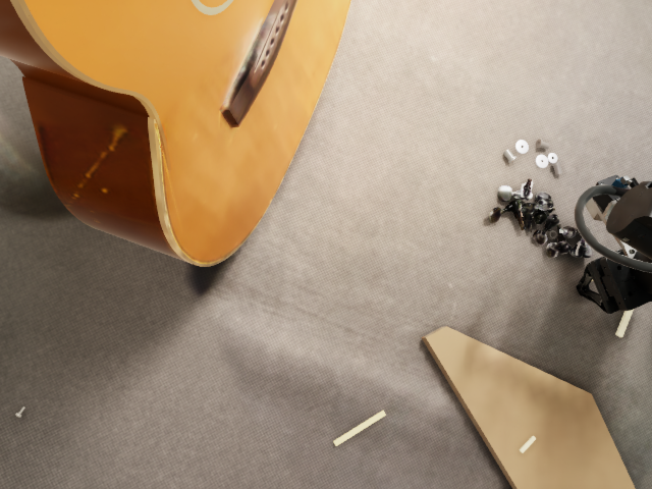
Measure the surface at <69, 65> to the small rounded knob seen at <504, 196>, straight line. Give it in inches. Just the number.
23.4
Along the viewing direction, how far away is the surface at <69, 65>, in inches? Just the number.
12.8
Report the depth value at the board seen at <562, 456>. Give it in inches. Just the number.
30.0
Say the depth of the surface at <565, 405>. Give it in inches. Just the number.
30.4
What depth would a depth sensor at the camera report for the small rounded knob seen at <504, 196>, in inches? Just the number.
31.7
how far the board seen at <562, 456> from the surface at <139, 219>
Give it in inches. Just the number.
22.3
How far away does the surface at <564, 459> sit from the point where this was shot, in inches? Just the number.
30.0
